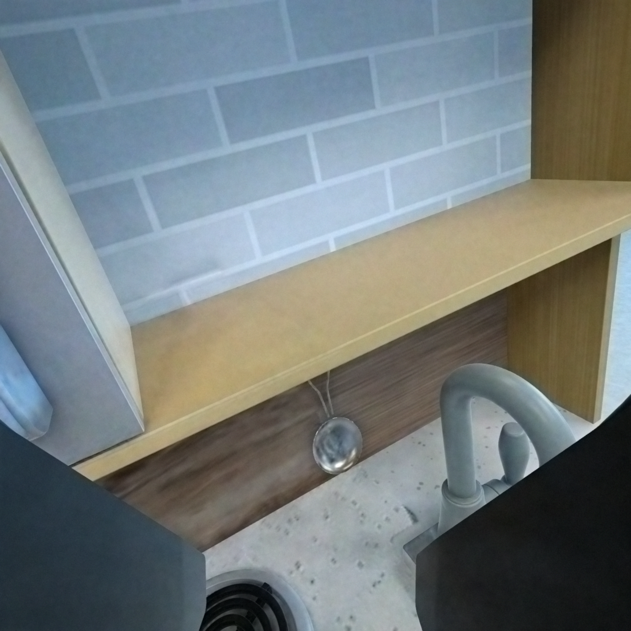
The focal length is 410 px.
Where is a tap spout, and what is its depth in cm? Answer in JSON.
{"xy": [511, 395], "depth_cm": 20.7}
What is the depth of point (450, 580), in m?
0.06
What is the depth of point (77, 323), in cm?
13.5
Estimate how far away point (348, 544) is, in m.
0.36
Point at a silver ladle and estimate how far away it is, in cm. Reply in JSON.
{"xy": [339, 442], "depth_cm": 39.9}
